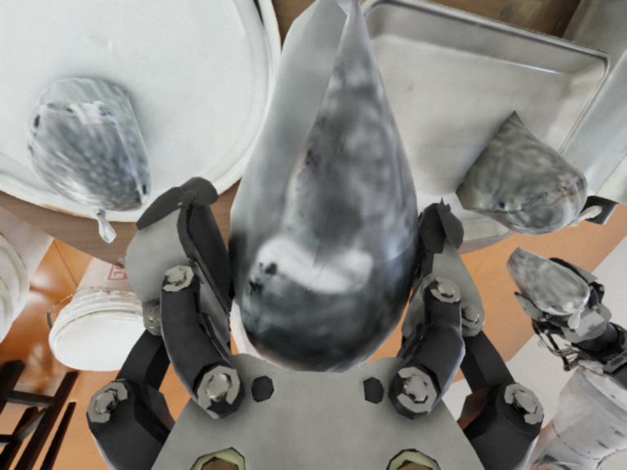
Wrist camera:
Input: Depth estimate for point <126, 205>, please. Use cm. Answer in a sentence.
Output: Point <126, 205> is at a depth of 25.1cm.
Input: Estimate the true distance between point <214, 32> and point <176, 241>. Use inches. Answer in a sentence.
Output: The distance separating point <214, 32> and point <176, 241> is roughly 10.4in.
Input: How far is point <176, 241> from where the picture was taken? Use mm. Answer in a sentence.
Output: The camera is separated from point <176, 241> by 82mm.
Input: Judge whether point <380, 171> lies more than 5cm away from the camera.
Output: yes
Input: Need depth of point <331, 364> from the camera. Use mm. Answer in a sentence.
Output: Point <331, 364> appears at a camera distance of 93mm.
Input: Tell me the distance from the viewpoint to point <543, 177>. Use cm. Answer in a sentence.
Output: Measured from the camera, point <543, 177> is 25.8cm away.
